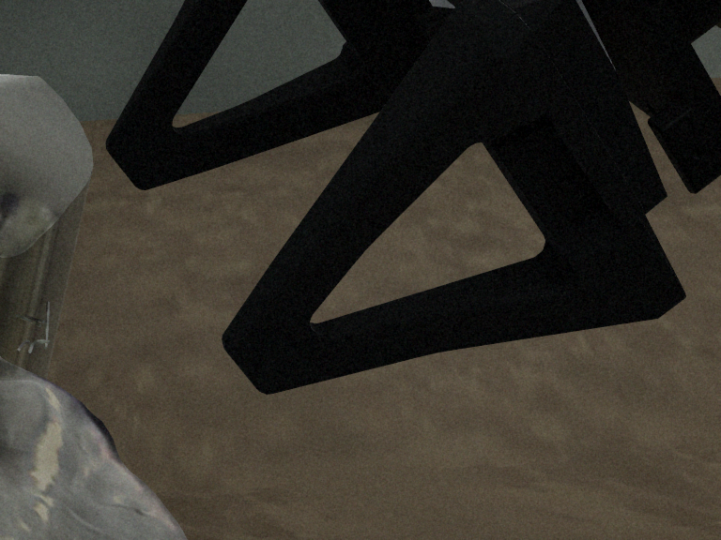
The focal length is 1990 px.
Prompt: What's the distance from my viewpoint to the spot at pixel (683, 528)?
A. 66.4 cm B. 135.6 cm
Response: B

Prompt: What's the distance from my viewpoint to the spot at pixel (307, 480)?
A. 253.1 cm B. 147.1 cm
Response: B

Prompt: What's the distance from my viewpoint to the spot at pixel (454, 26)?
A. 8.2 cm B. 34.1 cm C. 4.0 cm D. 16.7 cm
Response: B

